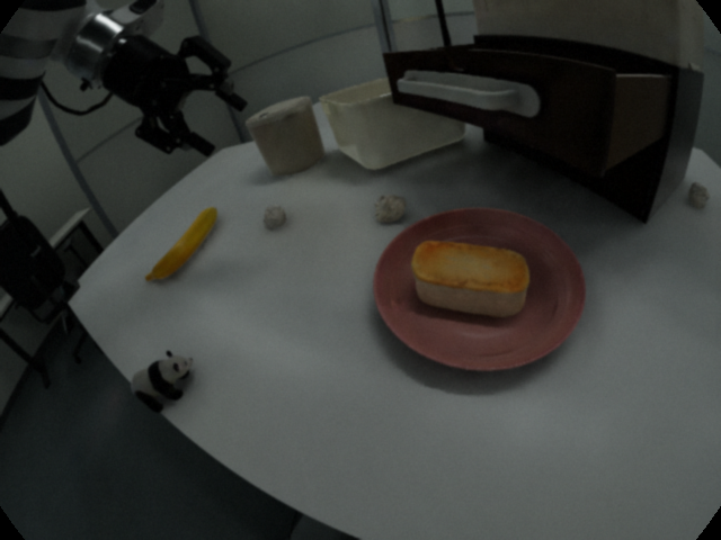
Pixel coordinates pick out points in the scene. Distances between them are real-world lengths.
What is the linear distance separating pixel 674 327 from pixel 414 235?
0.301 metres

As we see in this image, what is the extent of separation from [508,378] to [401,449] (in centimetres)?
9.8

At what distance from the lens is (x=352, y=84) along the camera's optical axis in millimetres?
1236

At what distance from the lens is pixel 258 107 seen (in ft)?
4.830

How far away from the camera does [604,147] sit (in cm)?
14.5

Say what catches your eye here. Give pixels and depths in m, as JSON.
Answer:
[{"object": "plate", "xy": [561, 272], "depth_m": 0.239}, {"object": "dark brown drawer cabinet", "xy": [552, 110], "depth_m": 0.172}, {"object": "yellow banana", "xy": [205, 218], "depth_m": 0.481}, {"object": "crumpled paper ball", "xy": [275, 217], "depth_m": 0.430}, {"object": "beige lidded bin", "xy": [290, 123], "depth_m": 0.506}]

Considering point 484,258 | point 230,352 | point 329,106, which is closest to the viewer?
point 484,258

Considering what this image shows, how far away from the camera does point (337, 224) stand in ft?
1.335

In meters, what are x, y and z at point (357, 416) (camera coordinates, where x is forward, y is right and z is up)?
(0.211, -0.002, -0.114)

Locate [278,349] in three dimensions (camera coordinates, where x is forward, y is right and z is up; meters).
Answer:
(0.276, -0.080, -0.078)

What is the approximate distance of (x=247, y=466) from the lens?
0.193 meters

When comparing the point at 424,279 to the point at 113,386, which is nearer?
the point at 424,279

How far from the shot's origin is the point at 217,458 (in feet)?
0.658

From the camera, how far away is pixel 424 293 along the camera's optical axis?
0.257 meters

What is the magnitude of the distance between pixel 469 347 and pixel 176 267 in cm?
44.6

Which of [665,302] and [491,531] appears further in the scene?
[665,302]

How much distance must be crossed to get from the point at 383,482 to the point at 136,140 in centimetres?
159.5

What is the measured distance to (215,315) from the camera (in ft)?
1.092
